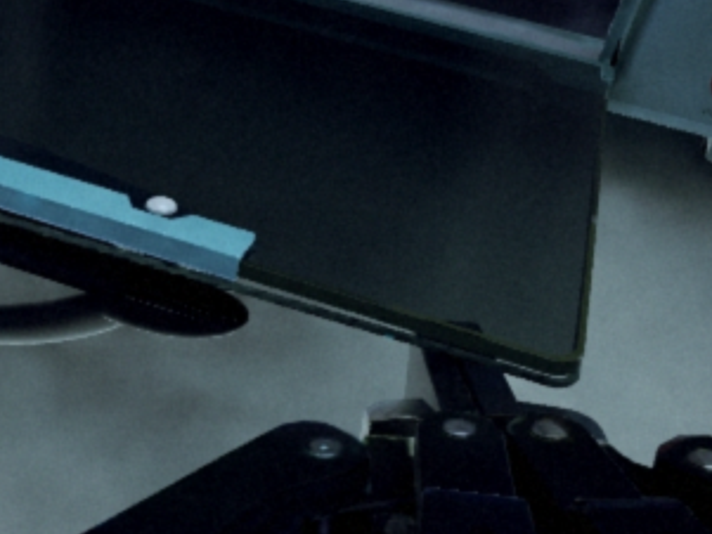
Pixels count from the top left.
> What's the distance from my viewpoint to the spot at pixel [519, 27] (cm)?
27.8
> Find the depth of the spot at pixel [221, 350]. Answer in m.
0.244
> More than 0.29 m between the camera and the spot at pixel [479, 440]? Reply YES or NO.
NO
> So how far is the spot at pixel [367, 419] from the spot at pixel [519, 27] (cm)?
17.4
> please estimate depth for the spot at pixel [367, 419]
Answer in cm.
13.5
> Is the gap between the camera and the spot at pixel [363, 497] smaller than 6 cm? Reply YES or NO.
NO
